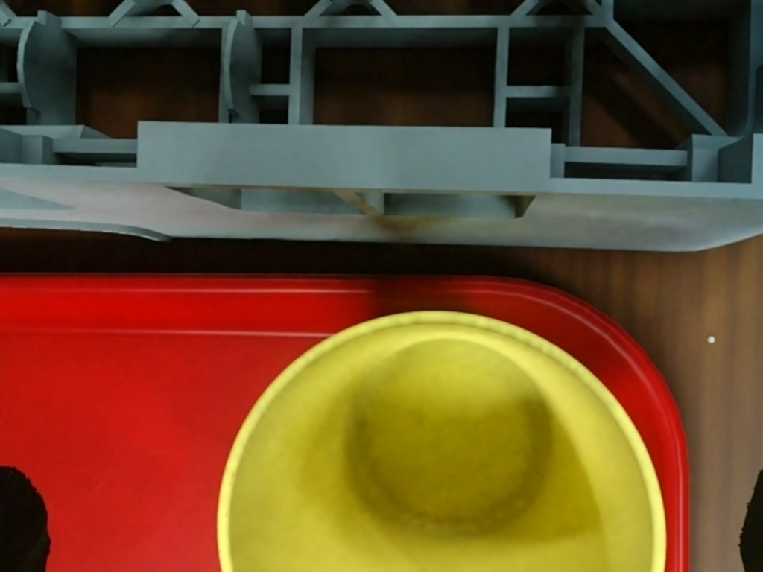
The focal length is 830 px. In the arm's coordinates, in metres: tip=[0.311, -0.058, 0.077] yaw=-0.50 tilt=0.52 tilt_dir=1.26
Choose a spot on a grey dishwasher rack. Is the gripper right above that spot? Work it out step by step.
Grey dishwasher rack: at (431, 178)
Going straight down, the gripper lands at: (433, 387)
Error right in the picture ≈ 0.003 m
Error up in the picture ≈ 0.045 m
Picture right, in the arm's axes = (cos(yaw), sin(yaw)) = (cos(-0.50), sin(-0.50)) = (0.878, -0.479)
Picture up, in the arm's axes = (-sin(yaw), cos(yaw)) = (0.479, 0.878)
Move = error right × picture right + error up × picture up = 0.003 × (0.878, -0.479) + 0.045 × (0.479, 0.878) = (0.024, 0.038) m
Target = tip + move = (0.311, -0.058) + (0.024, 0.038) = (0.335, -0.020) m
Length of the move = √(0.024² + 0.038²) = 0.045 m
Lined up (within 0.02 m)? 0.045 ≥ 0.02, so no
